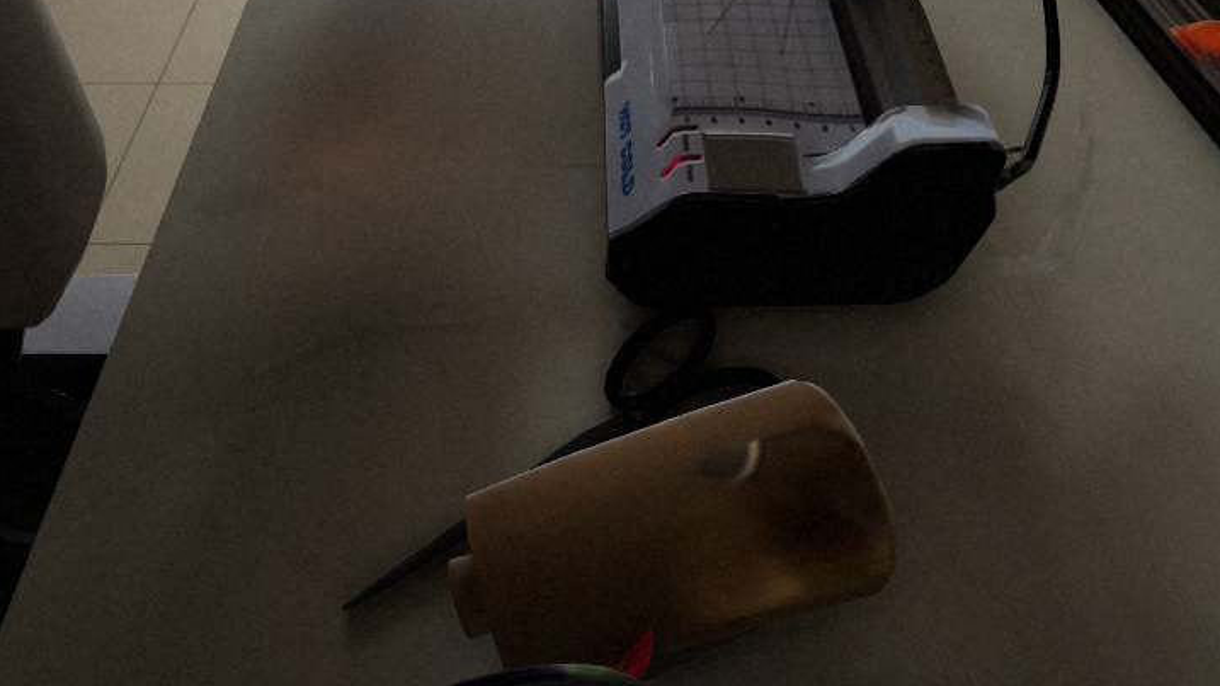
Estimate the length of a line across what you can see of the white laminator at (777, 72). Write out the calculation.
Real span ≈ 13.7 cm
Opposite edges: (599, 77), (945, 68)
Span in pixels = √((945 − 599)² + (77 − 68)²) = 346 px
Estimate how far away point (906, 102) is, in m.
0.25
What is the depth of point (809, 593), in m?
0.19
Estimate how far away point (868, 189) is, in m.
0.24
